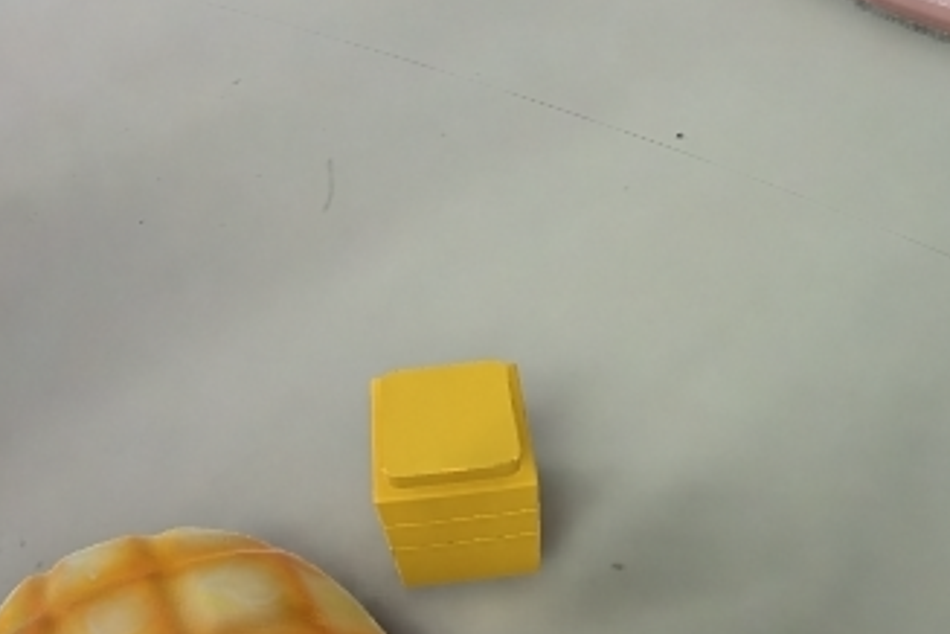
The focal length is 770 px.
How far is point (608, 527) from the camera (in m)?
0.177
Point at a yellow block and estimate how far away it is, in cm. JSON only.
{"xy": [457, 437], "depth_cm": 14.6}
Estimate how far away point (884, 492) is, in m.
0.181
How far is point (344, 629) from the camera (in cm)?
13.4
